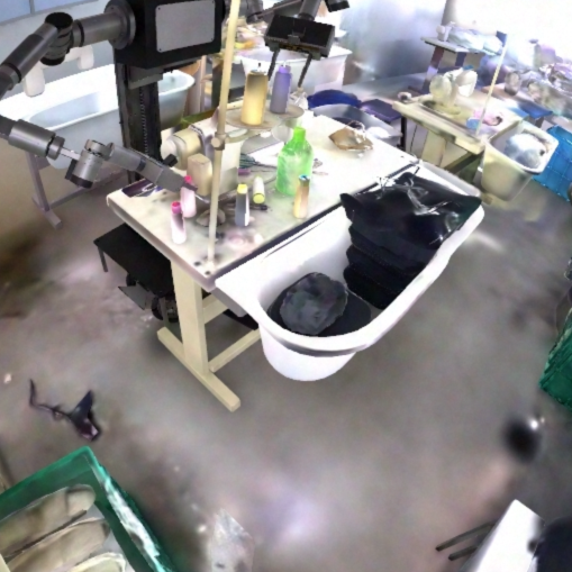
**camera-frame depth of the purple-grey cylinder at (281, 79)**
Its depth is about 87.7 centimetres.

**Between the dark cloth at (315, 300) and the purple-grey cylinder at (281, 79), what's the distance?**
approx 53.6 centimetres

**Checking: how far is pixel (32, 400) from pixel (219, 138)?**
It comes to 135.6 centimetres.

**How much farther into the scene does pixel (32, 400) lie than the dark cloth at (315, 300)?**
43.4 centimetres, approximately.

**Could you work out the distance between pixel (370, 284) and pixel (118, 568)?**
About 109.1 centimetres.

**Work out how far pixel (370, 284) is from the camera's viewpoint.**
Pixel (370, 284) sits about 127.0 centimetres away.

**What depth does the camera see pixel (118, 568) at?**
That's 80.2 centimetres.

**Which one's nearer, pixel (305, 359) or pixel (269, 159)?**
Pixel (305, 359).

